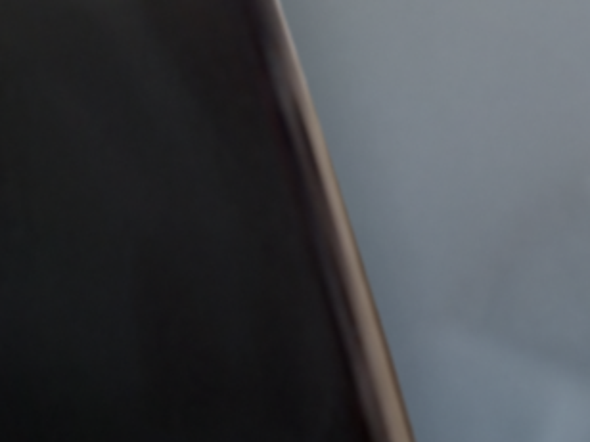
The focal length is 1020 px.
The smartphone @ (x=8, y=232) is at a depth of 14.1 centimetres.
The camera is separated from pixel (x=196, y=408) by 14.1 centimetres.
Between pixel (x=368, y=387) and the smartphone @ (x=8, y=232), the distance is 5.4 centimetres.
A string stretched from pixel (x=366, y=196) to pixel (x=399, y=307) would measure 1.8 centimetres.
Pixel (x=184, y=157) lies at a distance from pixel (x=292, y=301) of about 2.5 centimetres.
